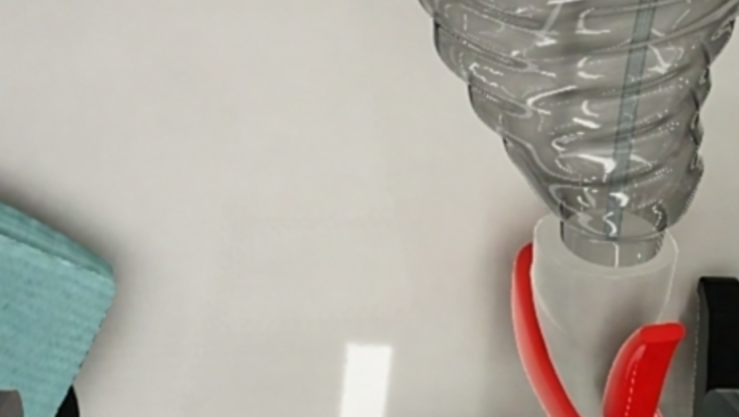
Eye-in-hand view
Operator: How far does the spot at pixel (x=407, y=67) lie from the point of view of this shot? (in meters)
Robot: approx. 0.351 meters
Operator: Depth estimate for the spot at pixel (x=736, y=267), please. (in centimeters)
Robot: approx. 39.6 centimeters
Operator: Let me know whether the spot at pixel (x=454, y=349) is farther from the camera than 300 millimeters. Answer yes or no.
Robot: yes
